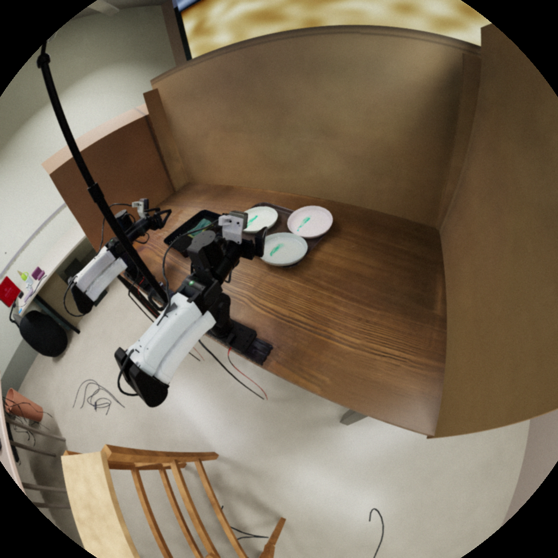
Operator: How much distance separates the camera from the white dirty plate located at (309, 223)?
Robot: 910 millimeters.
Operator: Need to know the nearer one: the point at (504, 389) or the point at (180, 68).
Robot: The point at (504, 389).
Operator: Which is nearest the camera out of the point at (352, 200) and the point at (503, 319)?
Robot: The point at (503, 319).
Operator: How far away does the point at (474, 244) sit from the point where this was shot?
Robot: 464 millimeters.
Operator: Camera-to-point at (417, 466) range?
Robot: 767 millimeters.
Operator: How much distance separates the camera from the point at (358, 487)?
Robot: 775 millimeters.
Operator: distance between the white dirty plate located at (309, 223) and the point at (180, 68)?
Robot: 1109 millimeters.
